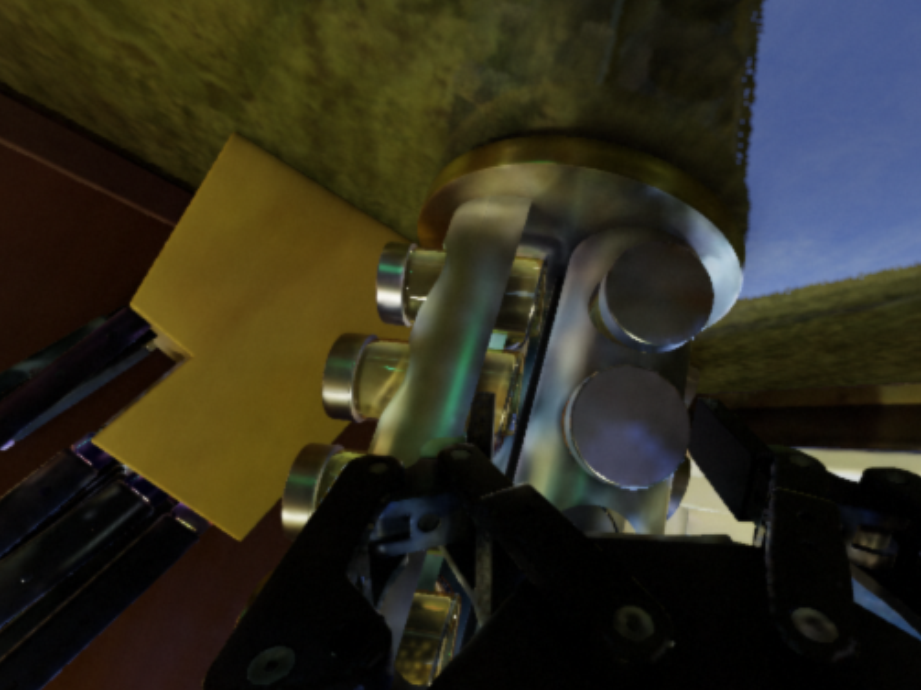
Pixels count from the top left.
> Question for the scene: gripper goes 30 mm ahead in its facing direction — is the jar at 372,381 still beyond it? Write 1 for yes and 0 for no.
1
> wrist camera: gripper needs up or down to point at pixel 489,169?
Up.
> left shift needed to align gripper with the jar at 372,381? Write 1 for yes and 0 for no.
1
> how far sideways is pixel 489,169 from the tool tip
35 mm left.
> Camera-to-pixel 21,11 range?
About 239 mm.
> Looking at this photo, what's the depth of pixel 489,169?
About 219 mm.
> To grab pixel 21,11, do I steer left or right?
Left.
